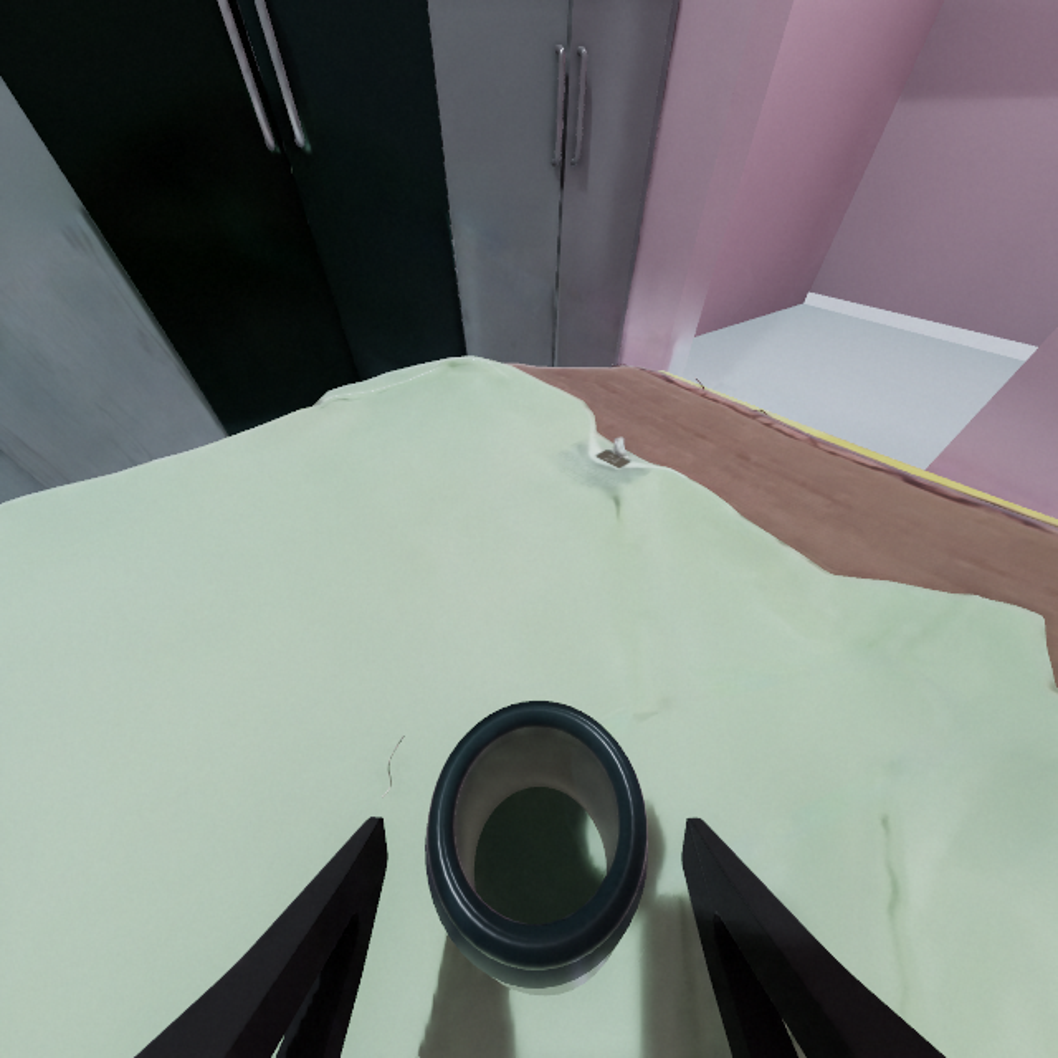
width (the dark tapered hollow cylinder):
2.8 cm
